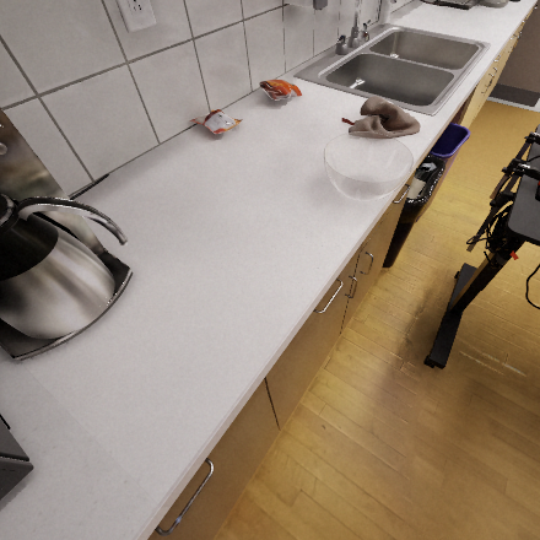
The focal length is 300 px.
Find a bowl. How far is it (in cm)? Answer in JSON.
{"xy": [360, 165], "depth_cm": 77.2}
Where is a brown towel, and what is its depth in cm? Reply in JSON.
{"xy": [403, 127], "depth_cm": 89.1}
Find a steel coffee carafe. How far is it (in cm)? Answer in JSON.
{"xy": [23, 262], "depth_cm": 39.3}
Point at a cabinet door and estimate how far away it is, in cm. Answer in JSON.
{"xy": [295, 366], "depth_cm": 80.6}
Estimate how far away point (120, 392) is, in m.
0.444
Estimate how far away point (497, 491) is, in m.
1.071
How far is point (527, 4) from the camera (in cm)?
185.7
